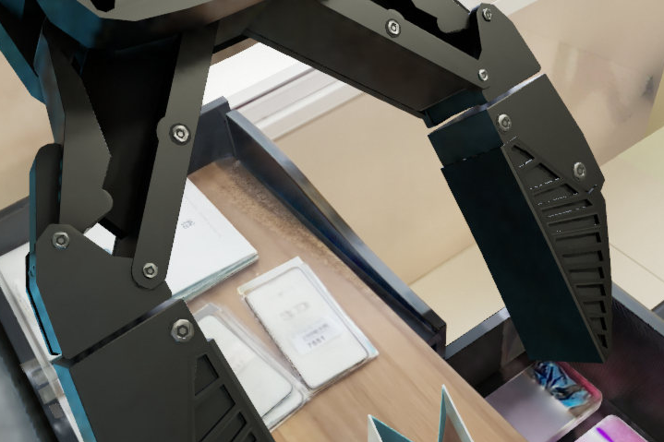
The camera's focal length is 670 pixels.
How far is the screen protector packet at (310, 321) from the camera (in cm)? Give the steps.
Actual size ≈ 6.7 cm
Edges: (279, 344), (331, 307)
Apparent size = √((331 − 279)² + (344 − 307)²) = 64 px
Distance = focal length × actual size / apparent size = 670 × 6.7 / 64 = 70.1 cm
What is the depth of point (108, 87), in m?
0.132
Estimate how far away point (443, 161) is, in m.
0.187
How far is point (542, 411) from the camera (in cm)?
74.6
